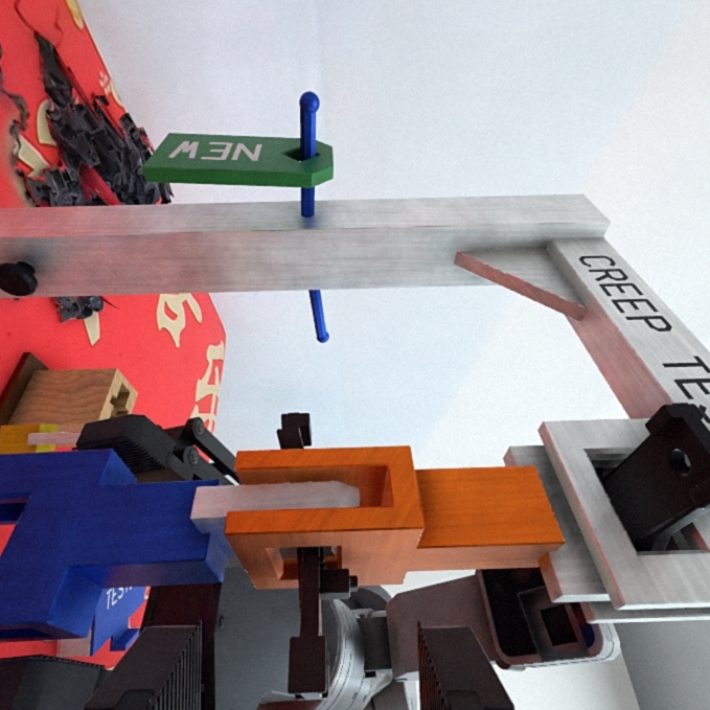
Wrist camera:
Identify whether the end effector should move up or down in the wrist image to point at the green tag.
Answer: Up.
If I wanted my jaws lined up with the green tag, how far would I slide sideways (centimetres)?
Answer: Left by 4.1 centimeters.
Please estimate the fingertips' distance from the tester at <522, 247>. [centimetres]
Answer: 14.2 centimeters.
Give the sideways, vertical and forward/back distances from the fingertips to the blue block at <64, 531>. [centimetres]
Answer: Left by 4.8 centimeters, up by 1.9 centimeters, forward by 0.8 centimeters.
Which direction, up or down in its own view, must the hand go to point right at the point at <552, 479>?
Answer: Up.
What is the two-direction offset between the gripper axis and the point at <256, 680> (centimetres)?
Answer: Left by 2.2 centimeters, down by 5.0 centimeters.
